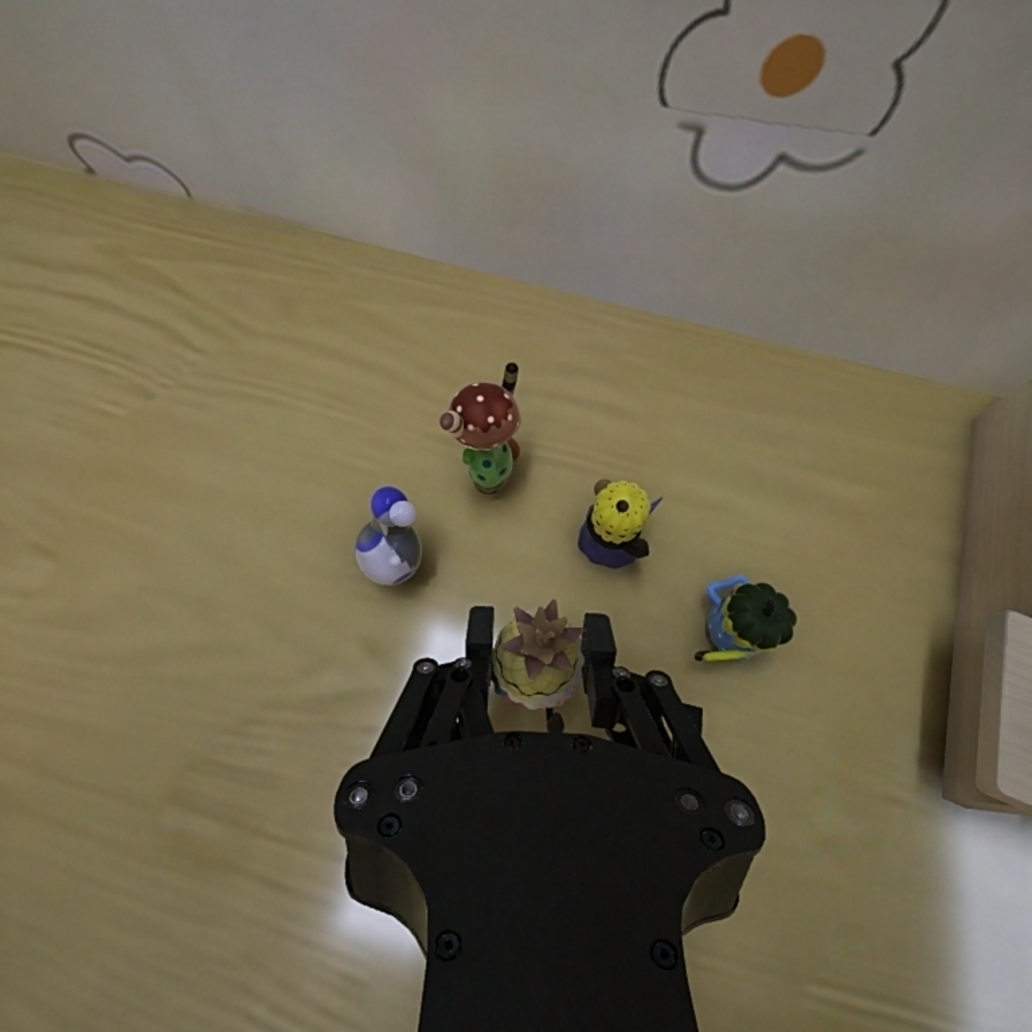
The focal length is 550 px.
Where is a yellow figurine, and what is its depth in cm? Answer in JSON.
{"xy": [538, 660], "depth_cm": 15.0}
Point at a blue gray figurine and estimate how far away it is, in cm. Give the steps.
Position in the image: (399, 561)
Endpoints: (357, 536), (417, 536)
Size in pixels = 417 - 357 = 60 px
Real size ≈ 2.4 cm
Distance = focal length · real size / size in pixels = 550 · 2.4 / 60 = 22.0 cm
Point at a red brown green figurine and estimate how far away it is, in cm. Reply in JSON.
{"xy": [480, 422], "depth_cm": 20.8}
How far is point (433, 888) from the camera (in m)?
0.099
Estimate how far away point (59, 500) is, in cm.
26.3
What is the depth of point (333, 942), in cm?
19.7
